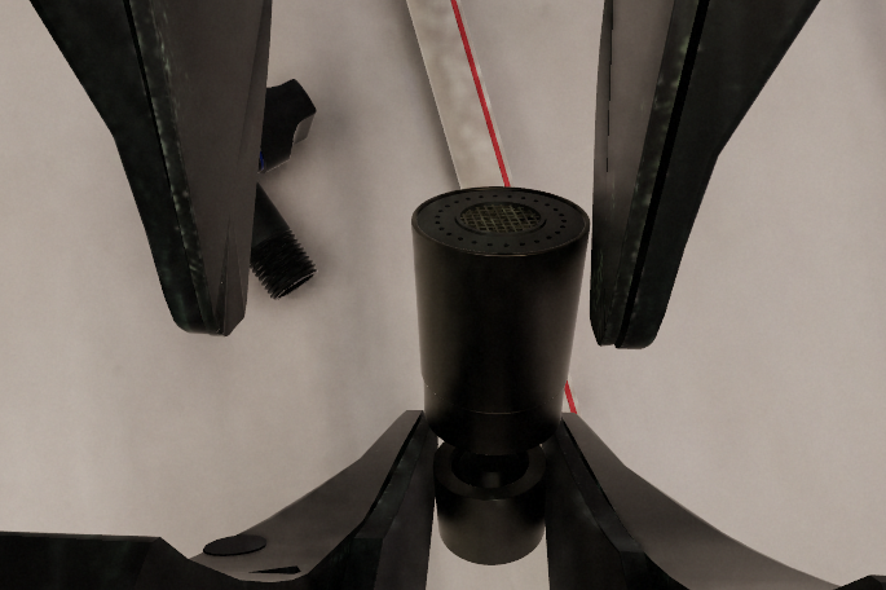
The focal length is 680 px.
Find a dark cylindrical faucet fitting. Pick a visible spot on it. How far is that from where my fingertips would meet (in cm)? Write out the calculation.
Where the fingertips would meet: at (490, 406), depth ~ 14.4 cm
Dark cylindrical faucet fitting: at (477, 276), depth ~ 10.1 cm
Ahead = object depth - fingertip depth = 10.1 - 14.4 = -4.3 cm
Right of the fingertips ~ -0.4 cm
Down from the fingertips ~ -2.1 cm
Distance = sqrt(ahead**2 + right**2 + down**2) = sqrt((-4.3)**2 + (-0.4)**2 + (-2.1)**2) = 4.8 cm
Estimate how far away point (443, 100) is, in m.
0.27
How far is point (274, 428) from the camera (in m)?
0.25
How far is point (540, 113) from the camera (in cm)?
30.7
